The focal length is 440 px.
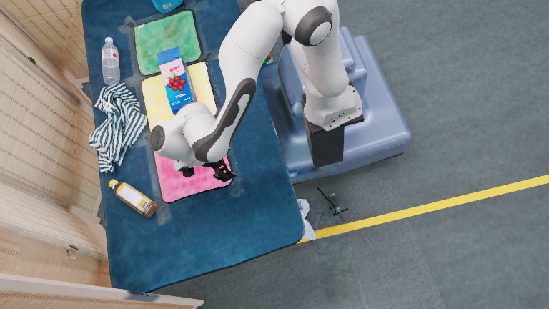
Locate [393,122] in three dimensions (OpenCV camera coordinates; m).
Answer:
(0.581, -0.155, 2.132)

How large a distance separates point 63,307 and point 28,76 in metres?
1.13

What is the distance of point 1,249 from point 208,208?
66.6cm

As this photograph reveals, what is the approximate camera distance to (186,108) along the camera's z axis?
1161 mm

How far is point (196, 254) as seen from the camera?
1.58m

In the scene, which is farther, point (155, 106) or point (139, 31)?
point (139, 31)

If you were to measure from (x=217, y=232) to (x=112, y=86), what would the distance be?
2.628 ft

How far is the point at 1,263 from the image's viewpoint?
48.62 inches

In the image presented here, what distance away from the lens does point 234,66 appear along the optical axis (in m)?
1.04

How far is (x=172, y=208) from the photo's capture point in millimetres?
1657

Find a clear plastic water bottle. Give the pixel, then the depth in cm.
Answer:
[109, 76], 183.2 cm

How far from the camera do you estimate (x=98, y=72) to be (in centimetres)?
192.9

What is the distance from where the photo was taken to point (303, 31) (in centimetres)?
103.1

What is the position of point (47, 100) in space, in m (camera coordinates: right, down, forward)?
(-1.024, -0.243, 1.970)

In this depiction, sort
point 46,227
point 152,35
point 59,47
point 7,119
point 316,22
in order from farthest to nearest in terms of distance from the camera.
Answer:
point 59,47 → point 152,35 → point 7,119 → point 46,227 → point 316,22

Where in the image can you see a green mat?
(177, 26)

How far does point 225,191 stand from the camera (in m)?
1.65

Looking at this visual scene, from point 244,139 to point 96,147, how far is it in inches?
23.48

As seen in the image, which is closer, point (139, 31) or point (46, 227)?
point (46, 227)
